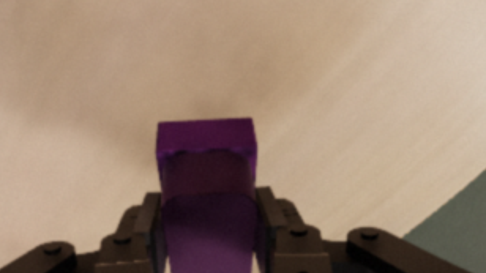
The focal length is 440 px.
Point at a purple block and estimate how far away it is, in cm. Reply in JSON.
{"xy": [223, 221], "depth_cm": 12.9}
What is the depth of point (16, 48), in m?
0.175
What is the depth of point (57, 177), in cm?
22.4
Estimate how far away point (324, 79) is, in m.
0.191
